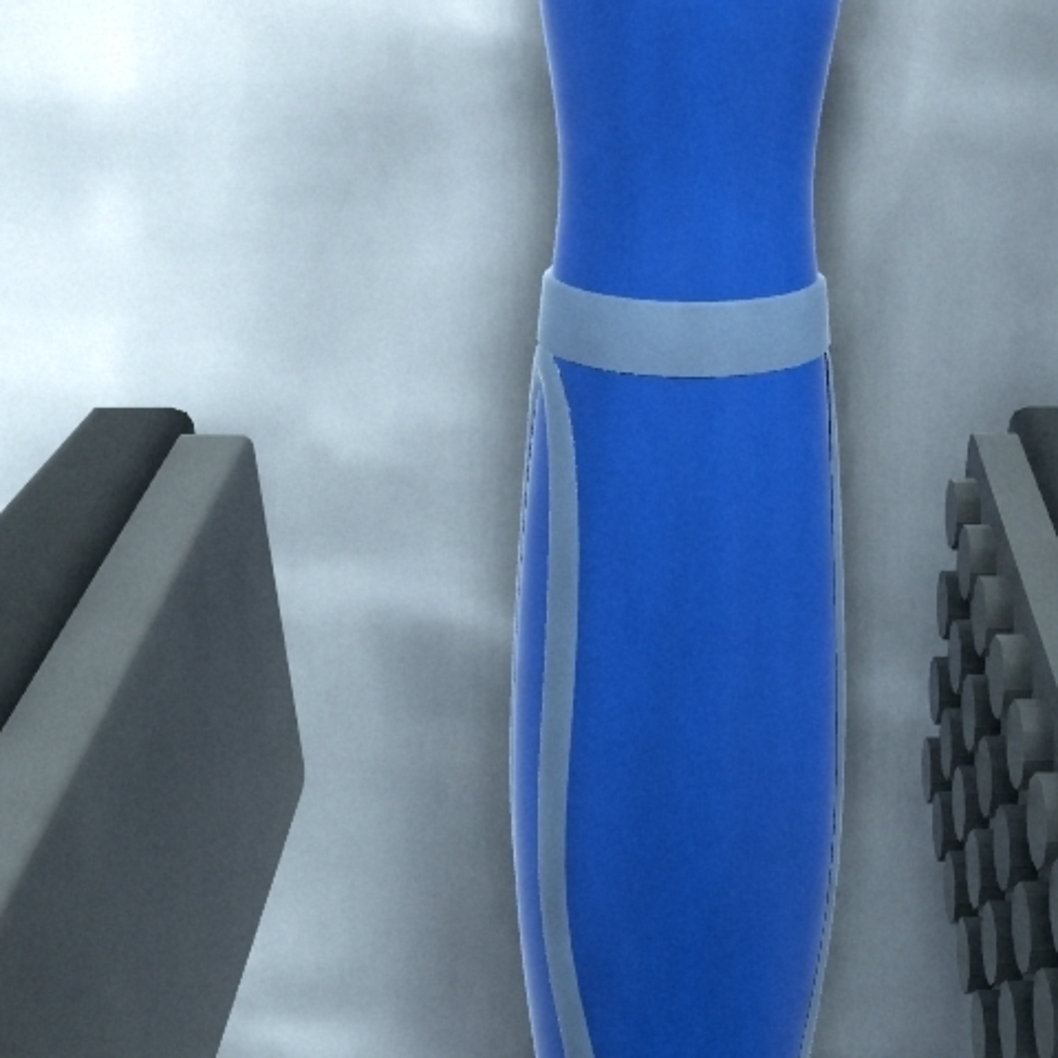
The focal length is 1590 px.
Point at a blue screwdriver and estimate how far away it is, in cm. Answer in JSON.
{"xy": [691, 510], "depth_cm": 8.8}
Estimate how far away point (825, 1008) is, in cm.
12.2
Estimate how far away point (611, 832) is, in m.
0.094
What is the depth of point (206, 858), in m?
0.064
